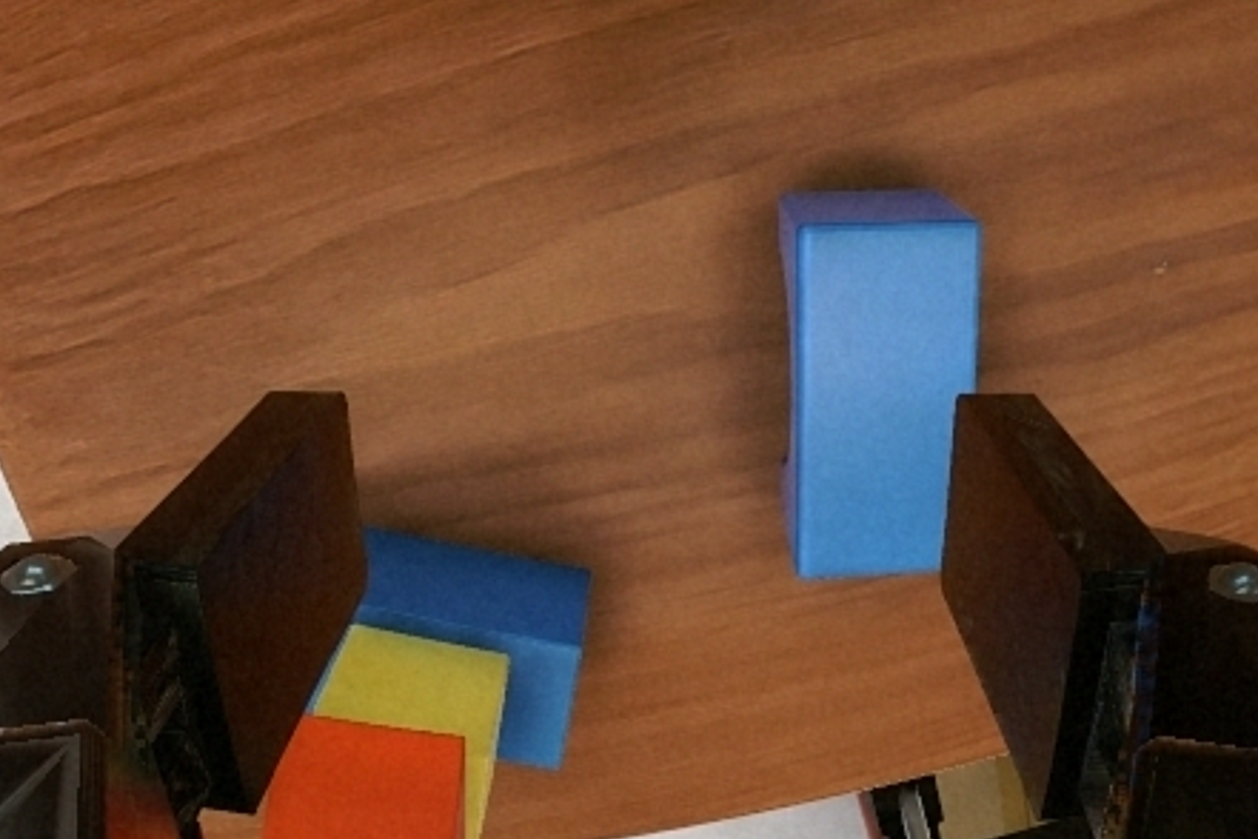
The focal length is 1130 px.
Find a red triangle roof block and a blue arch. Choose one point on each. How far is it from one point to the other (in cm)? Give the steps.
Red triangle roof block: at (352, 834), depth ~ 14.7 cm
Blue arch: at (891, 466), depth ~ 17.7 cm
Difference in the image plane ~ 9.6 cm
Depth difference = 17.7 - 14.7 = 3.0 cm
Distance = sqrt(difference in the image plane**2 + depth difference**2) = sqrt(9.6**2 + 3.0**2) = 10.1 cm
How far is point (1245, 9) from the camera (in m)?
0.187
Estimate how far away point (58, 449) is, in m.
0.208
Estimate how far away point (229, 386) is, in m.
0.205
